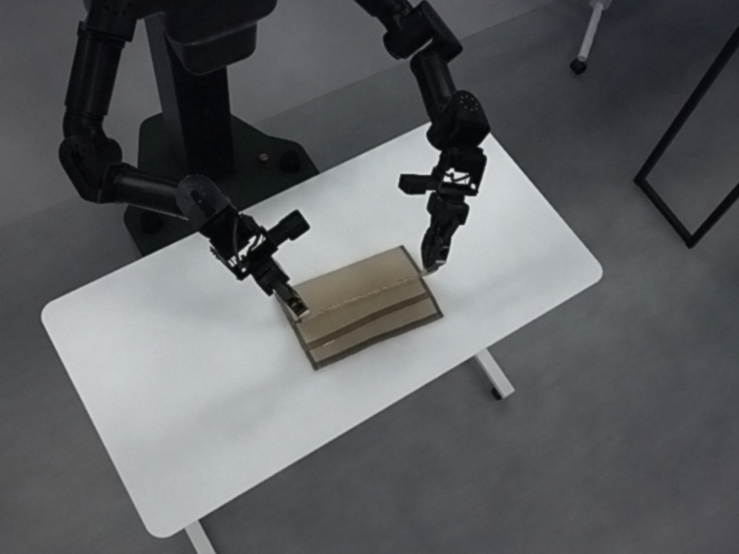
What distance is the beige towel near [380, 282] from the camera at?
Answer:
1.96 meters
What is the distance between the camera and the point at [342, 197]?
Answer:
2.09 meters
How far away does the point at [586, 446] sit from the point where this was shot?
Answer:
2.69 meters
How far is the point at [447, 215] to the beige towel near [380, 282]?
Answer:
0.28 meters
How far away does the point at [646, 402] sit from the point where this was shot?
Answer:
2.78 meters
